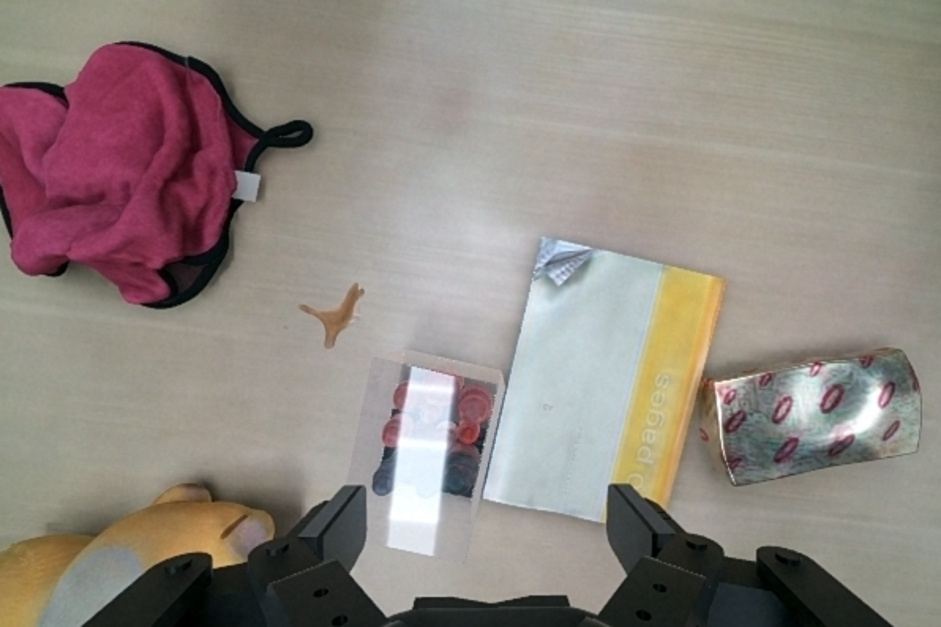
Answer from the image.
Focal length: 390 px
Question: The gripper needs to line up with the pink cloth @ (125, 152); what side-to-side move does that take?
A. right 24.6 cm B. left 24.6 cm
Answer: B.

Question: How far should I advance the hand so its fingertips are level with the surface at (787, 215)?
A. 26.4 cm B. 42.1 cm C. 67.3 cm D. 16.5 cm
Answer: D.

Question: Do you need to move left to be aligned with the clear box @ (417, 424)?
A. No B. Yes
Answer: B.

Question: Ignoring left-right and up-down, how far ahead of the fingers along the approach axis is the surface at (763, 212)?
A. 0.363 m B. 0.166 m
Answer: B.

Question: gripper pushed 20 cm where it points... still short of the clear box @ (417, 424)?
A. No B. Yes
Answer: A.

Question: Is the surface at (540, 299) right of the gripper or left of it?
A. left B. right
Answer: B.

